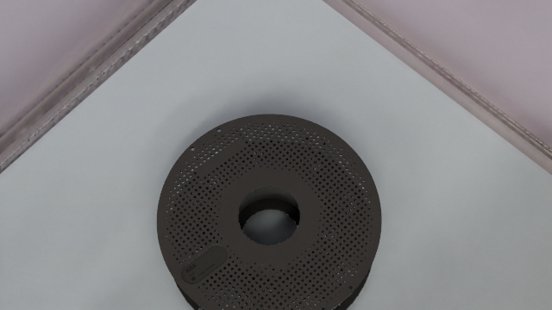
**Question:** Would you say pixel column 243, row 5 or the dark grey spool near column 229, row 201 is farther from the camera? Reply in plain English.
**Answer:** For pixel column 243, row 5 versus the dark grey spool near column 229, row 201, the deeper object is pixel column 243, row 5.

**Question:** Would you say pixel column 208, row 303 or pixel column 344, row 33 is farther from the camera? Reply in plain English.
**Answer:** For pixel column 208, row 303 versus pixel column 344, row 33, the deeper object is pixel column 344, row 33.

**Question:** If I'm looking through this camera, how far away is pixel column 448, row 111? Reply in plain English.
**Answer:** Along the camera's viewing axis, pixel column 448, row 111 is 0.862 meters out.

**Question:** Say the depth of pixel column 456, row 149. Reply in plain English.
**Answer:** The distance from the camera to pixel column 456, row 149 is 0.846 meters.

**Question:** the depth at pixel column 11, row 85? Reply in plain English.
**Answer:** Pixel column 11, row 85 has a depth from the camera of 0.877 meters.

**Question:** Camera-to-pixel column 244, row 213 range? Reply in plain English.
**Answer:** Looking through the camera, pixel column 244, row 213 is about 0.819 meters away.

